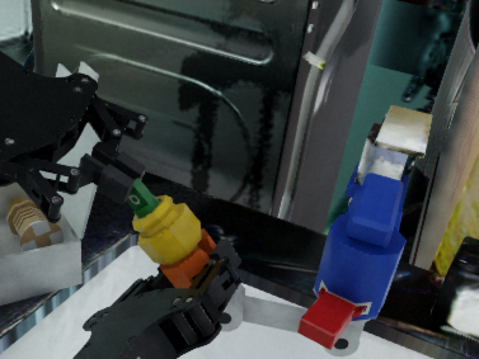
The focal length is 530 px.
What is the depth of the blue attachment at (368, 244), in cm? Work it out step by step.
True size ≈ 4.4 cm
Edge pixels: (329, 231), (401, 255)
Size in pixels = √((401 - 329)² + (255 - 231)²) = 76 px
Distance from the camera = focal length × true size / size in pixels = 530 × 4.4 / 76 = 30.7 cm
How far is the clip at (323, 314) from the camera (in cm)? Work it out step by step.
True size ≈ 2.3 cm
Edge pixels: (311, 306), (345, 328)
Size in pixels = √((345 - 311)² + (328 - 306)²) = 40 px
Distance from the camera = focal length × true size / size in pixels = 530 × 2.3 / 40 = 30.5 cm
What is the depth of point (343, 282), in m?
0.322
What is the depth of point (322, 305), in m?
0.318
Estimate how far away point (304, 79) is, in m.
0.828
